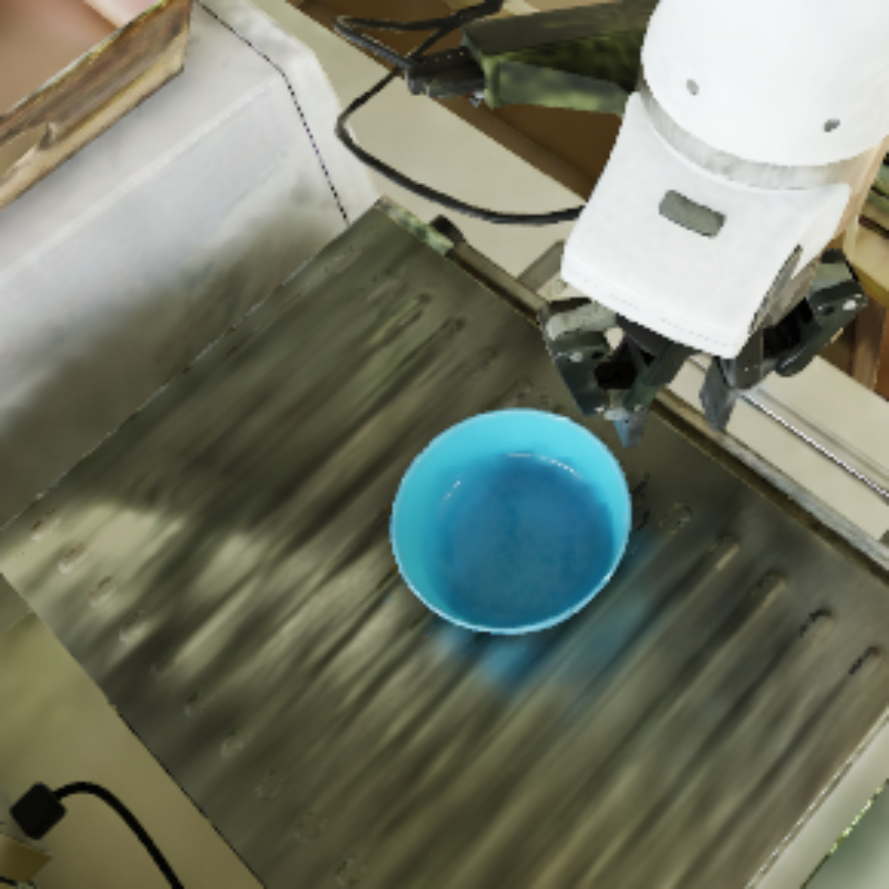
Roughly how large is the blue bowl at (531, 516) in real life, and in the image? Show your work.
Physical span ≈ 11.7 cm
Opposite edges: (393, 521), (631, 521)
Span in pixels = 631 − 393 = 238 px
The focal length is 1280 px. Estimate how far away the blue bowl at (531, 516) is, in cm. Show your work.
Distance = focal length × physical span ÷ span in pixels = 1280 × 11.7 ÷ 238 = 62.9 cm
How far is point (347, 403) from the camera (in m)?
0.711
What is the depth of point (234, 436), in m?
0.710
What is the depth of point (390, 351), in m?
0.725
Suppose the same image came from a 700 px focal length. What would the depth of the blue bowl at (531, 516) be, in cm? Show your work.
Distance = focal length × physical span ÷ span in pixels = 700 × 11.7 ÷ 238 = 34.4 cm
